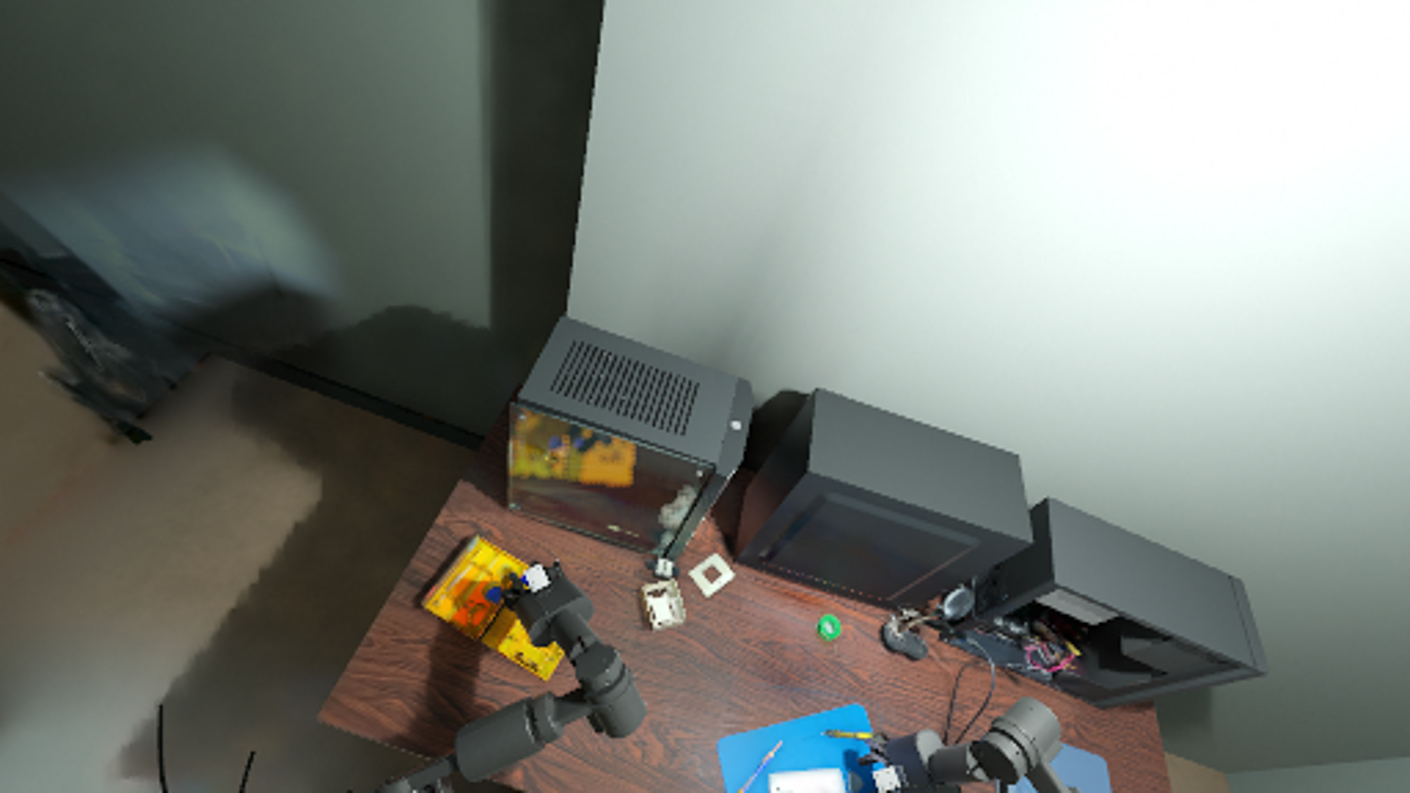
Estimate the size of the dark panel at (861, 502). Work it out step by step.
Physical size ≈ 47.4 cm
Edges: (760, 469), (1012, 553)
Size in pixels = sqrt((1012 - 760)^2 + (553 - 469)^2) = 266 px
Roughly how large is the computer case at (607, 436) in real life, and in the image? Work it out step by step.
Physical size ≈ 35.5 cm
Edges: (509, 402), (729, 479)
Size in pixels = sqrt((729 - 509)^2 + (479 - 402)^2) = 233 px
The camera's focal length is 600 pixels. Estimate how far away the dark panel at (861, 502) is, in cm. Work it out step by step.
Depth = focal length * physical size / size in pixels = 600 * 47.4 / 266 = 106.9 cm
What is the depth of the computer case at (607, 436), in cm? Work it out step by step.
Depth = focal length * physical size / size in pixels = 600 * 35.5 / 233 = 91.4 cm
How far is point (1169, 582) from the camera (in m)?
1.073
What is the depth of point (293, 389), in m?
2.011
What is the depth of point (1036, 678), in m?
1.291
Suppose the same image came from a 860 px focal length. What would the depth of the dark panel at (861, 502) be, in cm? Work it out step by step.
Depth = focal length * physical size / size in pixels = 860 * 47.4 / 266 = 153.2 cm
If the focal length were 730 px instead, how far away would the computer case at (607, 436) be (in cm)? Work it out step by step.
Depth = focal length * physical size / size in pixels = 730 * 35.5 / 233 = 111.2 cm
